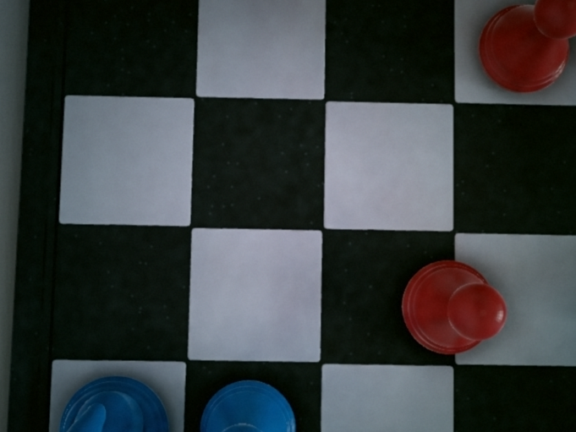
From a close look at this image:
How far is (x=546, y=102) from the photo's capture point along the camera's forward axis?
0.119 meters

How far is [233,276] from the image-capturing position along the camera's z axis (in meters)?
0.116

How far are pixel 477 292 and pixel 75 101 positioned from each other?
0.071 metres

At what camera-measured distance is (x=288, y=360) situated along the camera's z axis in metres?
0.114

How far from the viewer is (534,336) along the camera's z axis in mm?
115

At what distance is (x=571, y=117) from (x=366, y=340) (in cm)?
5.1

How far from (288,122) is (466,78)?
31mm

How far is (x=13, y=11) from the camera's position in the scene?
0.449 feet

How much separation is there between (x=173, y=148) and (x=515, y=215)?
0.190 feet

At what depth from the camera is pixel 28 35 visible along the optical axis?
4.77 inches

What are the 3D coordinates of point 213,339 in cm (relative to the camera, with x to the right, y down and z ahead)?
(-1.2, 2.0, 11.5)

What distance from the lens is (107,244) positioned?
11.6 centimetres

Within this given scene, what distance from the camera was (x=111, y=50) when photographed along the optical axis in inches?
4.69

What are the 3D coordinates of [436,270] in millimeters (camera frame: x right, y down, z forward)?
(24, 9, 112)

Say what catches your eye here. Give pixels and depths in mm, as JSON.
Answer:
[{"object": "blue pawn", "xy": [247, 428], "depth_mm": 95}, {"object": "red pawn", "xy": [457, 299], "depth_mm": 96}]
